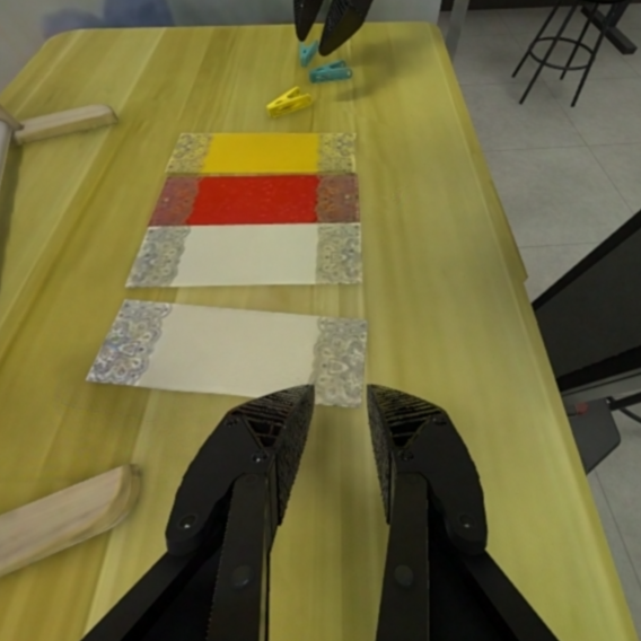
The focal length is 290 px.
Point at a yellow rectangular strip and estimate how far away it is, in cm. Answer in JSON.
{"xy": [291, 152], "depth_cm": 33.3}
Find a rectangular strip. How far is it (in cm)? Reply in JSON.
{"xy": [282, 342], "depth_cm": 23.1}
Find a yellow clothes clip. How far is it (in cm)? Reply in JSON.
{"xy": [275, 110], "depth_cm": 35.9}
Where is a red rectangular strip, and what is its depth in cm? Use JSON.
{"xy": [212, 205], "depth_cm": 29.7}
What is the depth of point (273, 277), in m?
0.258
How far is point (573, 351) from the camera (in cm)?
38.1
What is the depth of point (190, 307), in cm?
24.5
